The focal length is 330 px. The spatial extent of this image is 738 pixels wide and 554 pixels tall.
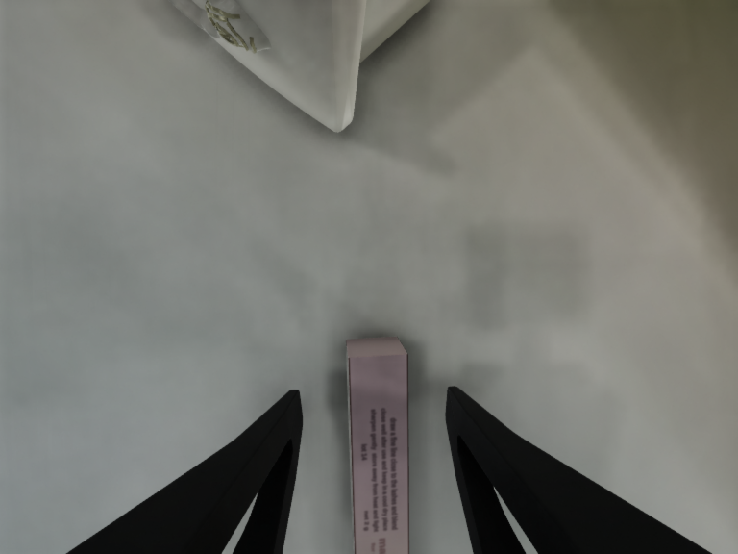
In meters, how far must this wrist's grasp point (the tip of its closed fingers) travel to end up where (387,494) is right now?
0.038

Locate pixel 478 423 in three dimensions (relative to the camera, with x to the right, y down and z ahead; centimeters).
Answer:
(2.6, 3.6, 8.1)

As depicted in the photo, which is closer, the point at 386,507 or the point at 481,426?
the point at 481,426

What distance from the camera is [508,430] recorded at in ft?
0.253

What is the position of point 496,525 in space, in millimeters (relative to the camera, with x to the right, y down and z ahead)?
(32, 63, 84)

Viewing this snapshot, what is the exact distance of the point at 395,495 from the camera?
0.395 feet

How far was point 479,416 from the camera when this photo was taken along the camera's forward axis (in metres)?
0.084

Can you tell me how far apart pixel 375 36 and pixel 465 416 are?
0.116 meters

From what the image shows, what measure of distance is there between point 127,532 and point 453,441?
0.083 metres

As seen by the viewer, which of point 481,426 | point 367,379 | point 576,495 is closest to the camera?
point 576,495

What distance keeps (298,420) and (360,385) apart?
0.075 feet

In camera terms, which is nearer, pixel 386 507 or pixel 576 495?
pixel 576 495

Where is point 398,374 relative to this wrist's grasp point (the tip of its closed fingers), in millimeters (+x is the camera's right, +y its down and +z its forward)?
(9, -9, 3)

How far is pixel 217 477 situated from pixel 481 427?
0.188 ft

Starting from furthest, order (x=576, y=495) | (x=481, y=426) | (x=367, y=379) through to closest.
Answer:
(x=367, y=379), (x=481, y=426), (x=576, y=495)

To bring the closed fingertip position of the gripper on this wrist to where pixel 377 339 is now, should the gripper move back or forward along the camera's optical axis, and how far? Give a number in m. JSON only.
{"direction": "forward", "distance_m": 0.019}

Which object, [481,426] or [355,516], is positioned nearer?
[481,426]

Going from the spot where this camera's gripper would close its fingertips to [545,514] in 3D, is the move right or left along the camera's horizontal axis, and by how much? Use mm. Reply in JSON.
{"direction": "right", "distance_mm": 26}

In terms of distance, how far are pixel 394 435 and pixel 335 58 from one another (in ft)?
0.369

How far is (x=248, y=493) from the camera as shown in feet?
0.219

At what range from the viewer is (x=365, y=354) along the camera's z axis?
11.4 centimetres

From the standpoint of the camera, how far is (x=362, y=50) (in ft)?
0.347

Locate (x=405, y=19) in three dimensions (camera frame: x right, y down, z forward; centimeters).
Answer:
(1.2, -8.6, 11.1)

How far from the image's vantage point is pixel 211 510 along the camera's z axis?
0.053 metres

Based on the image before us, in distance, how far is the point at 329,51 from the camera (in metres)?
0.061

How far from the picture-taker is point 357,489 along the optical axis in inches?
4.67

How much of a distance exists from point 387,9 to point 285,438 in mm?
123
